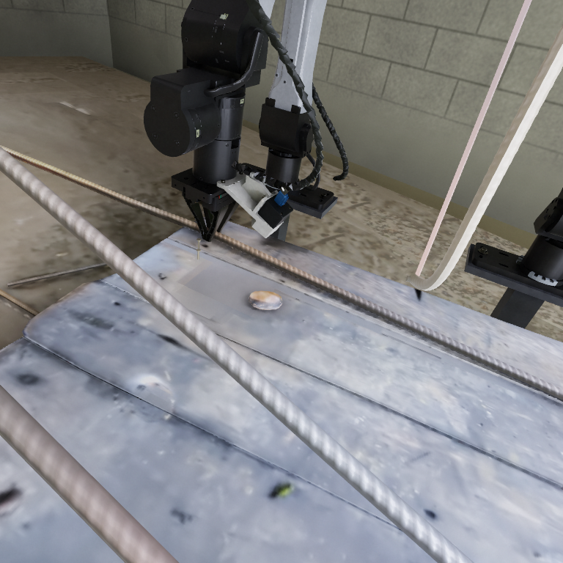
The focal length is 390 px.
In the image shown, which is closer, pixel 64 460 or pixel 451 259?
pixel 64 460

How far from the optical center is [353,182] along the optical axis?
225.7 centimetres

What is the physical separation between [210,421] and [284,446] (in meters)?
0.068

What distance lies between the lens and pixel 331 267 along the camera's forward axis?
1.870ft

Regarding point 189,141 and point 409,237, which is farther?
point 409,237

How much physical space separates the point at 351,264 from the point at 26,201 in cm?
127.6

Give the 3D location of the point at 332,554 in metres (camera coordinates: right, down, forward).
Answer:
(0.036, 0.193, 0.278)

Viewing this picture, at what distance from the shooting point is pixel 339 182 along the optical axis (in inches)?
87.13

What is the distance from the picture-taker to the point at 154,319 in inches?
17.09

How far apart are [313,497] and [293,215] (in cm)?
157.3

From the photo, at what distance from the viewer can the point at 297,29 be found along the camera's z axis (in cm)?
55.7

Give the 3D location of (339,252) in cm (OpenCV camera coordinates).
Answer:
(23.9, -11.9, 160.6)

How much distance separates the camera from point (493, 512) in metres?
0.320

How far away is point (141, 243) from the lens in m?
1.429

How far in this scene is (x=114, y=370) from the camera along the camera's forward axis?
373 mm

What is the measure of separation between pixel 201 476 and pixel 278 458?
64 millimetres

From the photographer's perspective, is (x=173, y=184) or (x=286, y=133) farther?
(x=286, y=133)

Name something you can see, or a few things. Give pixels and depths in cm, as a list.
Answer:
- thin ribbed rod (42, 276): 117.9 cm
- long ribbed rod (528, 378): 42.7 cm
